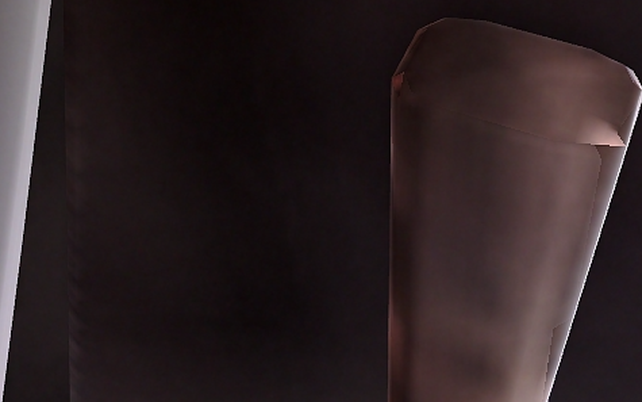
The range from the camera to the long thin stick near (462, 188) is 6 cm.
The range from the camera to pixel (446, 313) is 7 cm.
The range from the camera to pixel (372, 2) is 8 cm.
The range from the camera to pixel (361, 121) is 9 cm.
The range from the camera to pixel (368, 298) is 11 cm.
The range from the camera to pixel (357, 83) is 8 cm.
